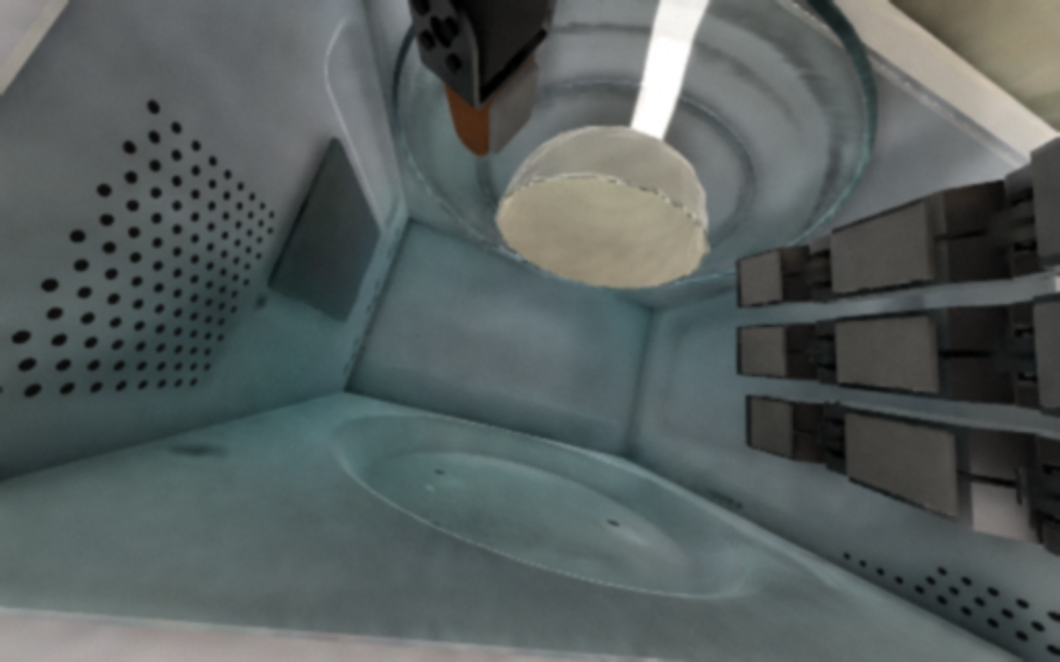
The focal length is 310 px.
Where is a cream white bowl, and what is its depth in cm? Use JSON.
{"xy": [574, 224], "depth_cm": 19.8}
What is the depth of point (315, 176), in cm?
12.6
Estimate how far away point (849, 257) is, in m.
0.13
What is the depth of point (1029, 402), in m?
0.09
